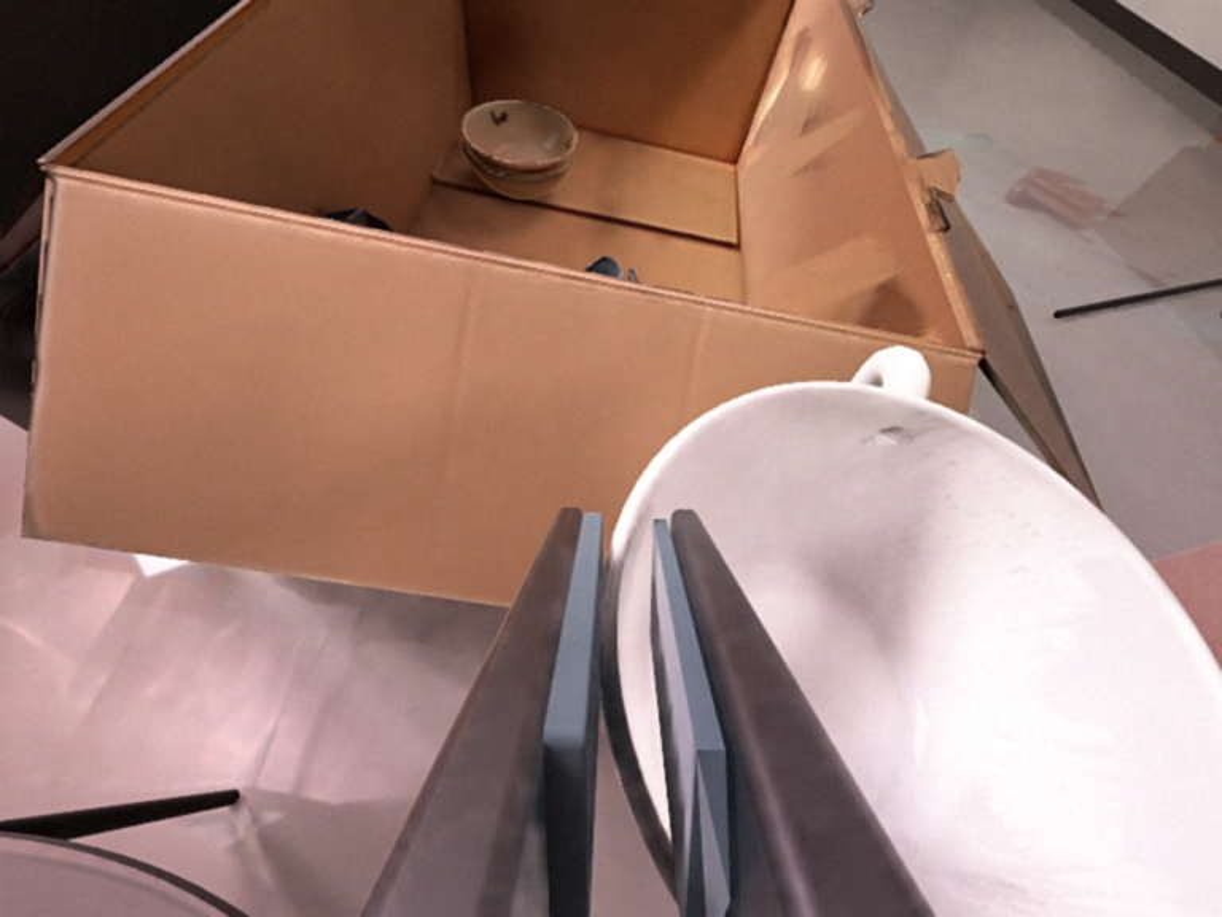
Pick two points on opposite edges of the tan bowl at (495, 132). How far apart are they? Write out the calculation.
True span ≈ 13.1 cm
Edges: (463, 138), (577, 138)
Span in the image = 577 - 463 = 114 px
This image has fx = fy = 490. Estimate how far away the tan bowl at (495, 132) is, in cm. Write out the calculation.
Distance from the camera = focal length · true span / span in the image = 490 · 13.1 / 114 = 56.3 cm
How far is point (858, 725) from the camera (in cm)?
10.7
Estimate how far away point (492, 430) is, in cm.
20.9
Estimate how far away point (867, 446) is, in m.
0.100
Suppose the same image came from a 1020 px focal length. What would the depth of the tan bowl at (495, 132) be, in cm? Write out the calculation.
Distance from the camera = focal length · true span / span in the image = 1020 · 13.1 / 114 = 117.2 cm
